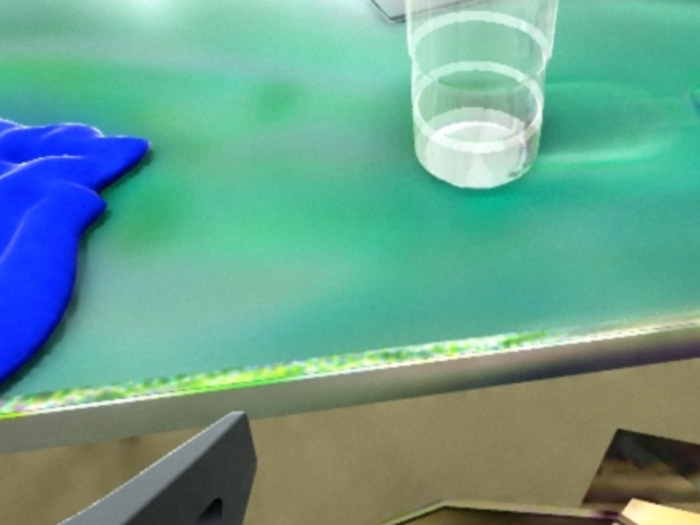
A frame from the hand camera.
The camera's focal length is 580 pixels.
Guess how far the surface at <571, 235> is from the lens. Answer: 274 millimeters.
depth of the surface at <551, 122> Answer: 331 millimeters.
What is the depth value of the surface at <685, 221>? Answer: 268 millimeters.
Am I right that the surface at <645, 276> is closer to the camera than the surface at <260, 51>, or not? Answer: Yep.
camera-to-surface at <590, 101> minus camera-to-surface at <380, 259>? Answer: 55 millimeters.
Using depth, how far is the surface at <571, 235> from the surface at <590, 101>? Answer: 117 millimeters.
